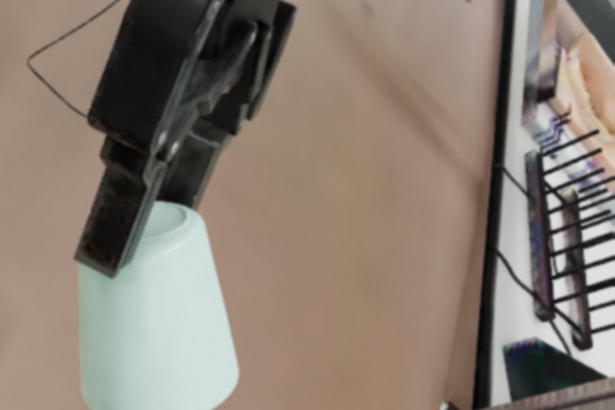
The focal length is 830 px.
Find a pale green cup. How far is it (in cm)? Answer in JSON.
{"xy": [183, 342], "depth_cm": 36.2}
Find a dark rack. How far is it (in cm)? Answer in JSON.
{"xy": [578, 298], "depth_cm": 121.2}
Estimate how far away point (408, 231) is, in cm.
98.1
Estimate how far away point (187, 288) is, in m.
0.359
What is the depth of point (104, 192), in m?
0.326
